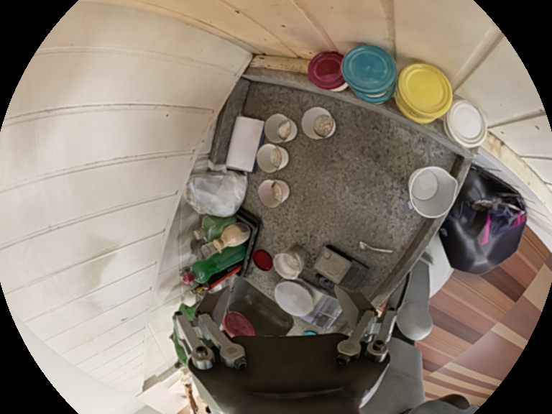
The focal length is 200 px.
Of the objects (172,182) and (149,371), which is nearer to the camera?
(172,182)

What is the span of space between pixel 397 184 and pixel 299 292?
0.412 m

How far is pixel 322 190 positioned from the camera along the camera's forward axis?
0.486 metres

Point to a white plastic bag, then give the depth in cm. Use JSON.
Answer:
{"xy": [226, 201], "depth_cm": 57.9}

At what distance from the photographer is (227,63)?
1.214 ft

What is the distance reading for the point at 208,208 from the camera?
0.566 metres

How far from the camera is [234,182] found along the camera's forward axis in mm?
576

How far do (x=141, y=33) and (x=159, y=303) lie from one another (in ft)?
2.912

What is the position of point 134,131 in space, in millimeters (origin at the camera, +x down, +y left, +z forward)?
(-144, 268, 288)

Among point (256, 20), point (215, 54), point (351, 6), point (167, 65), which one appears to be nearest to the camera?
point (351, 6)

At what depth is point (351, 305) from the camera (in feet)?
0.409

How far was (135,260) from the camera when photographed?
41.4 centimetres

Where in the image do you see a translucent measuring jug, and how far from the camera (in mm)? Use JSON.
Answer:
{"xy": [428, 191], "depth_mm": 344}

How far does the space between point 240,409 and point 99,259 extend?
486 mm

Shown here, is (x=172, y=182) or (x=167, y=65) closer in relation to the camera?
(x=167, y=65)

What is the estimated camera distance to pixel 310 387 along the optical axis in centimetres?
5.2

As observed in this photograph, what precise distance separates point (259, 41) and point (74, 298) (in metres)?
0.734

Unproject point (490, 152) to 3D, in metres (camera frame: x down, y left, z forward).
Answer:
(-0.102, -0.403, 0.200)

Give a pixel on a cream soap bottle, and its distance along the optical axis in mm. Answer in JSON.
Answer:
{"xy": [234, 231], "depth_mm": 586}

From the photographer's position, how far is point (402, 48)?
0.515ft

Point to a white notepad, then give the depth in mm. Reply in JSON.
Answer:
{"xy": [238, 154], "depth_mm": 566}

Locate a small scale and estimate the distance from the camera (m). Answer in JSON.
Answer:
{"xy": [330, 267], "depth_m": 0.492}
